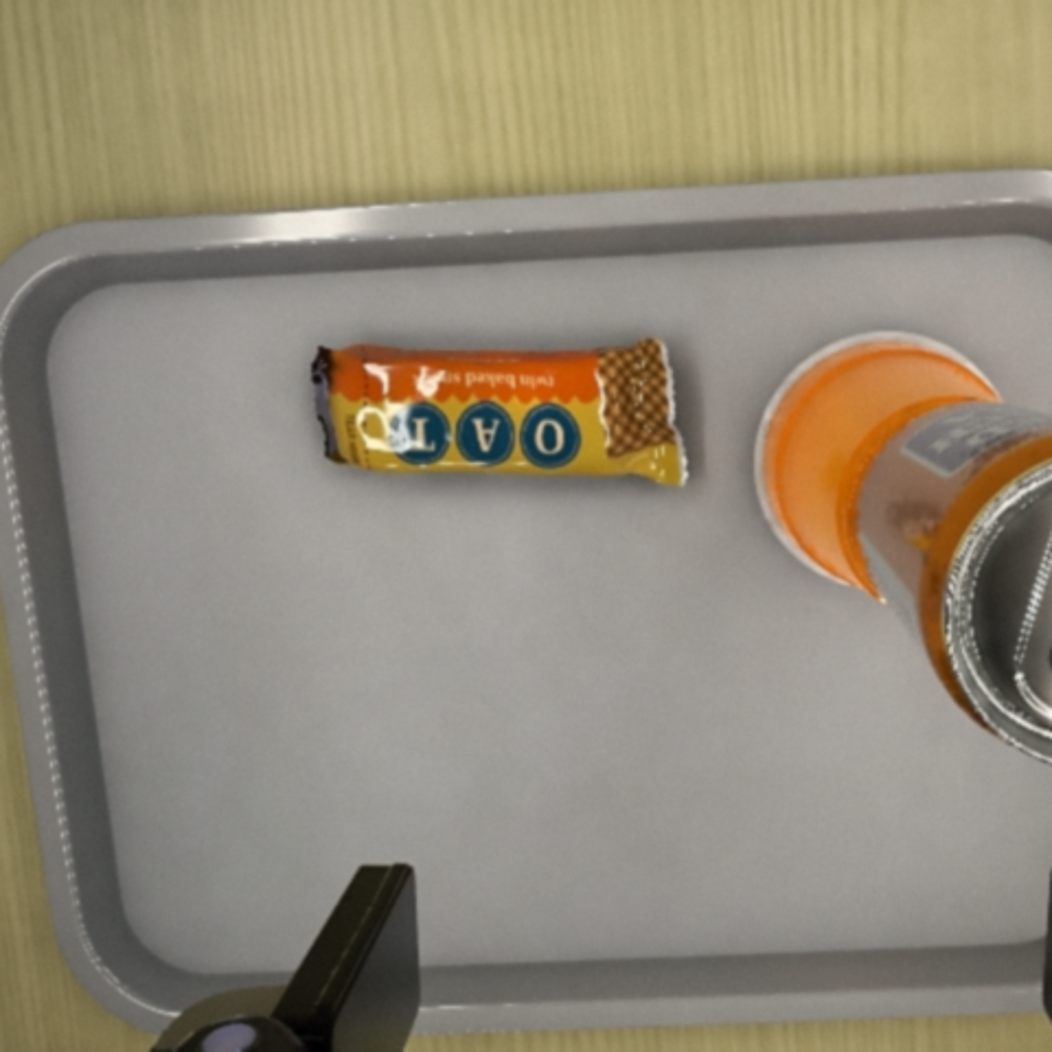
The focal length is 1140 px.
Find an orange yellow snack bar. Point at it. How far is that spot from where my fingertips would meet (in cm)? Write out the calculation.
Where the fingertips would meet: at (728, 883), depth: about 16.6 cm
Orange yellow snack bar: at (369, 397), depth: about 37.9 cm
Ahead = object depth - fingertip depth = 37.9 - 16.6 = 21.3 cm
Right of the fingertips: about -11.2 cm
Down from the fingertips: about -9.5 cm
Total distance = sqrt(ahead^2 + right^2 + down^2) = sqrt(21.3^2 + (-11.2)^2 + (-9.5)^2) = 25.9 cm
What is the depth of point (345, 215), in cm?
38.0
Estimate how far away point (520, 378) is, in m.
0.377
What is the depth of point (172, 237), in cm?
38.3
